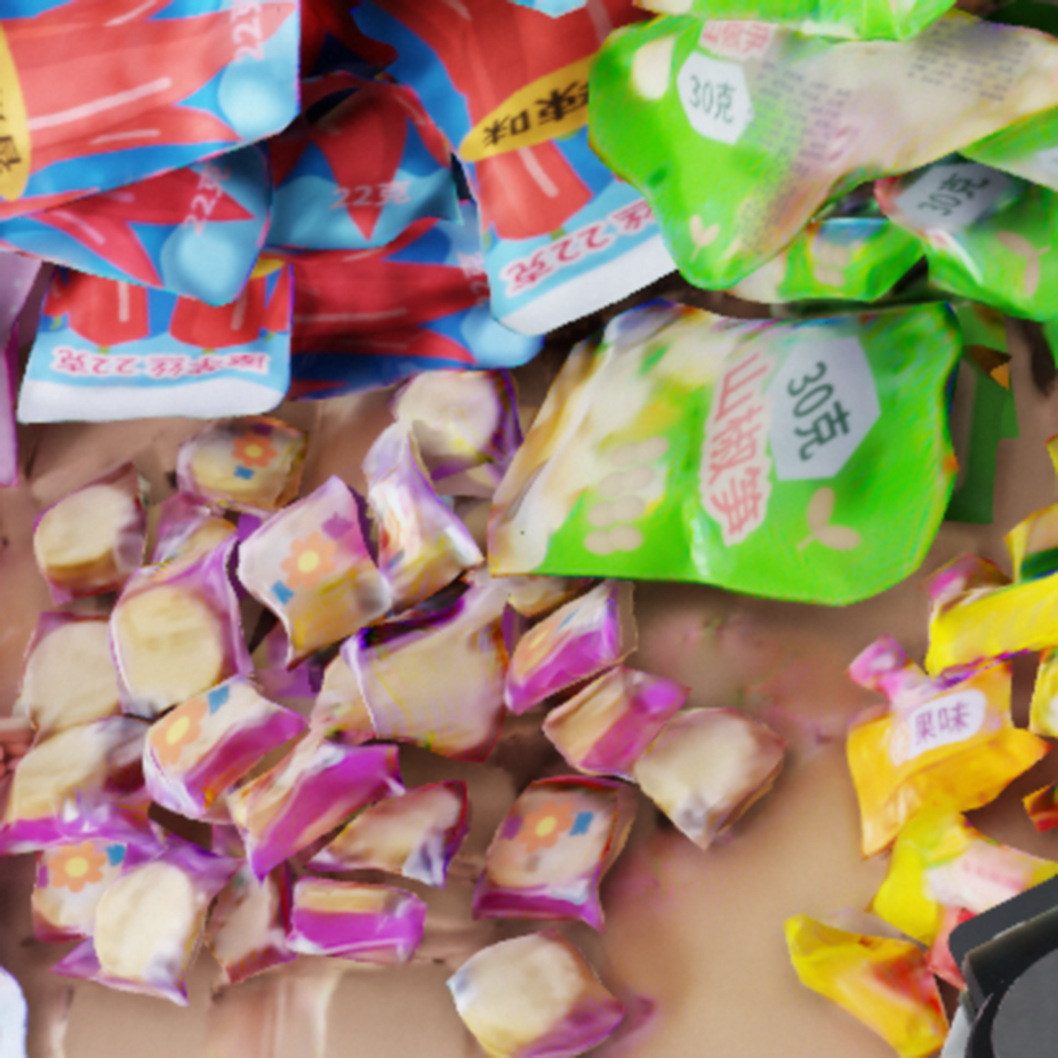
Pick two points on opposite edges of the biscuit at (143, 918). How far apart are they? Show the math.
True size ≈ 5.3 cm
Opposite edges: (118, 987), (175, 835)
Size in pixels = √((175 - 118)² + (987 - 835)²) = 162 px
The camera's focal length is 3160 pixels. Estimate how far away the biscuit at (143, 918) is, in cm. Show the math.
Distance from the camera = focal length × true size / size in pixels = 3160 × 5.3 / 162 = 103.4 cm
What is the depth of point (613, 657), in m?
1.03
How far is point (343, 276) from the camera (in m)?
1.11
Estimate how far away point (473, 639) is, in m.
1.04
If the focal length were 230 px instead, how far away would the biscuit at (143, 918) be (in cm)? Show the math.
Distance from the camera = focal length × true size / size in pixels = 230 × 5.3 / 162 = 7.5 cm
